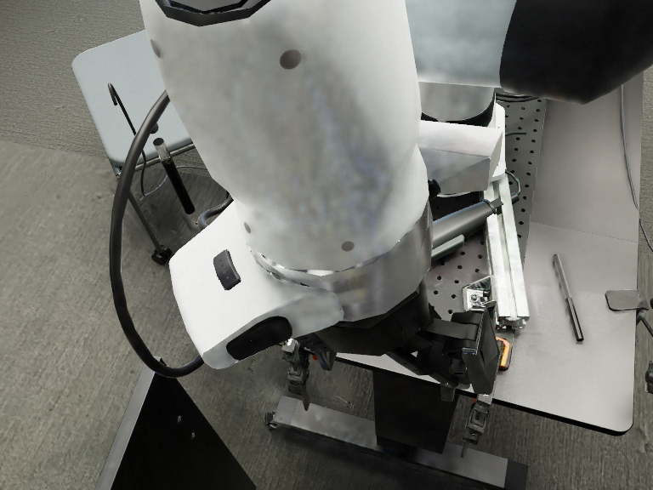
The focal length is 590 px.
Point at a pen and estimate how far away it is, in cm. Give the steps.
Location: (578, 337)
Edges: (568, 297), (580, 341)
Apparent size = √((580 − 568)² + (341 − 297)²) = 46 px
Physical size ≈ 6.5 cm
Distance = focal length × physical size ÷ apparent size = 590 × 6.5 ÷ 46 = 83.4 cm
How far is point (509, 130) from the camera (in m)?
1.013
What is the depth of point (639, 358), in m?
1.569
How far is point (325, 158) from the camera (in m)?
0.187
